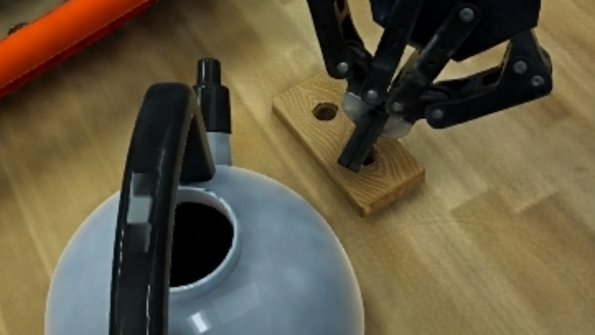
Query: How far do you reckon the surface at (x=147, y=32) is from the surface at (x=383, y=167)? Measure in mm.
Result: 182 mm
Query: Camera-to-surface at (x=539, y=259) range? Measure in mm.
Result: 412 mm
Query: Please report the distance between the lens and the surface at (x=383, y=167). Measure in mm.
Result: 437 mm
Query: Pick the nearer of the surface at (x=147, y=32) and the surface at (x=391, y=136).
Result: the surface at (x=391, y=136)
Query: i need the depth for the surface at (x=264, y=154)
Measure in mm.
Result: 462 mm
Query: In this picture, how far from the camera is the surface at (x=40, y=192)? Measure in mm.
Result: 458 mm
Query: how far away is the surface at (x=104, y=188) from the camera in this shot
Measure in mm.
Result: 456 mm
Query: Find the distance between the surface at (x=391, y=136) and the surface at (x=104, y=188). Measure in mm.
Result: 156 mm
